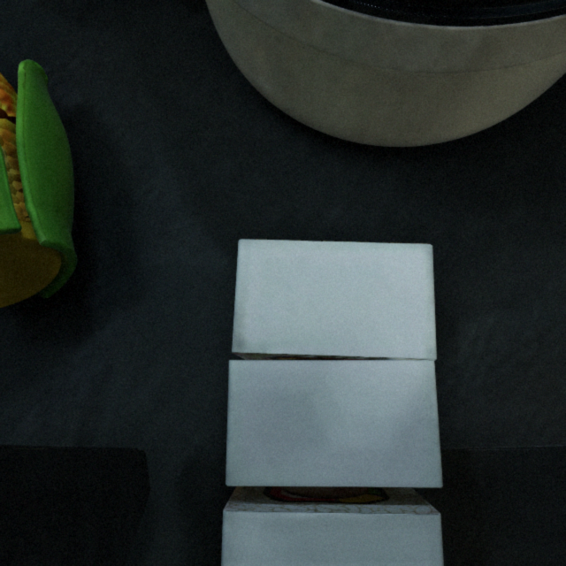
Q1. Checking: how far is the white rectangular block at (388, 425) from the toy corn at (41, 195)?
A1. Approximately 8 cm.

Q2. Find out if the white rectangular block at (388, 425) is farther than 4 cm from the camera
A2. Yep.

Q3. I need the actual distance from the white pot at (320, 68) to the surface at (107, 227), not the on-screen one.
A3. Approximately 7 cm.

